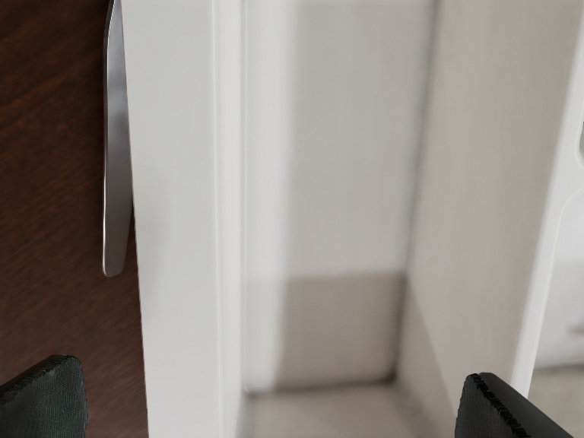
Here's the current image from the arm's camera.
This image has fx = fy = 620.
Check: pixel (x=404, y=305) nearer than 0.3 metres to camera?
Yes
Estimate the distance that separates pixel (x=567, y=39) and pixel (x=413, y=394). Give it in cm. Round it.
12 centimetres
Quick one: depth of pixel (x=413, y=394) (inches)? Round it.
8 inches
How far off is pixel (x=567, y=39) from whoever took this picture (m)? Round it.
0.13 metres
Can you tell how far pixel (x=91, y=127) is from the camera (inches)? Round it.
6 inches
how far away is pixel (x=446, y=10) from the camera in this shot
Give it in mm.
162 millimetres
